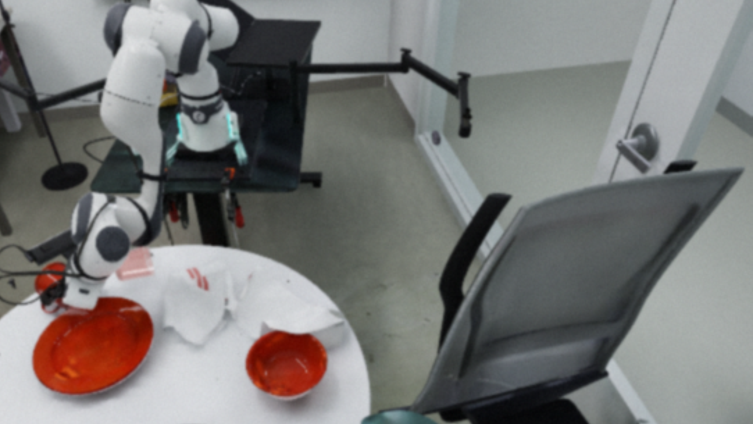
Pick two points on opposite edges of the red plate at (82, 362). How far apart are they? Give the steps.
Physical span ≈ 25.8 cm
Edges: (32, 366), (152, 328)
Span in pixels = √((152 − 32)² + (366 − 328)²) = 126 px
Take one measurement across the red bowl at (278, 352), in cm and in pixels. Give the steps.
Physical span ≈ 16.4 cm
Edges: (246, 361), (326, 369)
Span in pixels = √((326 − 246)² + (369 − 361)²) = 80 px
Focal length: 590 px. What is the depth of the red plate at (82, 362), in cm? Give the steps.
Depth = focal length × physical span ÷ span in pixels = 590 × 25.8 ÷ 126 = 120.8 cm
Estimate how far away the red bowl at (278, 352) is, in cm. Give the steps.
Depth = focal length × physical span ÷ span in pixels = 590 × 16.4 ÷ 80 = 121.0 cm
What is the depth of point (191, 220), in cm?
280.9
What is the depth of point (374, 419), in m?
1.12
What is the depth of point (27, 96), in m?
1.72
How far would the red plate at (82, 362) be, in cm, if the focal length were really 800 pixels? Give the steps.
Depth = focal length × physical span ÷ span in pixels = 800 × 25.8 ÷ 126 = 163.8 cm
